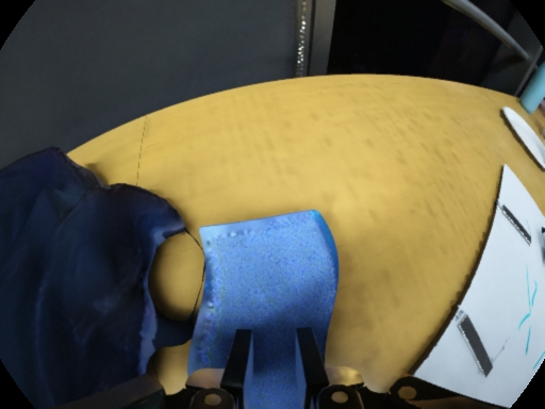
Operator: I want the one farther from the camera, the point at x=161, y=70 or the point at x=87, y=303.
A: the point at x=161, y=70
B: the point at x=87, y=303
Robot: A
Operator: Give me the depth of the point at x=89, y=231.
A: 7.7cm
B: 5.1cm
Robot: A
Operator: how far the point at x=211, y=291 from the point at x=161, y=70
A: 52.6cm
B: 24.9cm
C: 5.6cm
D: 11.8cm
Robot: B
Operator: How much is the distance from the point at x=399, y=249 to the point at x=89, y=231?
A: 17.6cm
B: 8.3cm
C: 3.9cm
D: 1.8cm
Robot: A
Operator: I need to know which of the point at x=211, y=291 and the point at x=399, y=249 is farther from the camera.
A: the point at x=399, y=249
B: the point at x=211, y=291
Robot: A
